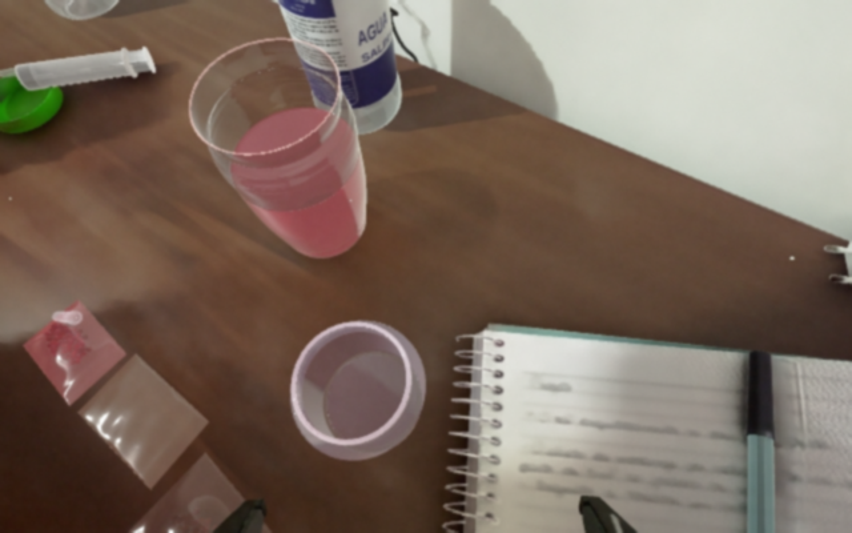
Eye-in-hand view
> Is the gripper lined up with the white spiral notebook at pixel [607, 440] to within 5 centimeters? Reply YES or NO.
NO
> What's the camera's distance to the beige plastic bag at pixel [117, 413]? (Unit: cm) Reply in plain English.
Estimated at 24.4 centimeters.
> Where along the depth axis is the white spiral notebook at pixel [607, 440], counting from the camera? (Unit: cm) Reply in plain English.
Approximately 20.7 centimeters.
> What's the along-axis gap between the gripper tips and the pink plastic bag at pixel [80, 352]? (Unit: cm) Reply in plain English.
13.3 centimeters along the approach axis.
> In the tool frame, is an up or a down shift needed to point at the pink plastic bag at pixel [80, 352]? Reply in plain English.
It's down.
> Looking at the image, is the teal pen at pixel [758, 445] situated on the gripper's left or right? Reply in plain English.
Right!
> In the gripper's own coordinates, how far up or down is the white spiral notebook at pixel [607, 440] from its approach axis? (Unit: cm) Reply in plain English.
Shift 5.9 centimeters down.
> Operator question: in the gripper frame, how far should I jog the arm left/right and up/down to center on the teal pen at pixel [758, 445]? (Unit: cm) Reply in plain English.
It's 15.1 centimeters right and 5.1 centimeters down.
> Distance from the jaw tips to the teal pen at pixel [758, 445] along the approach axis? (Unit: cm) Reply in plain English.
It's 6.4 centimeters.
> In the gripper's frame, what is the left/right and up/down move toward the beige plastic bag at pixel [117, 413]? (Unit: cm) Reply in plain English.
It's 17.5 centimeters left and 7.5 centimeters down.
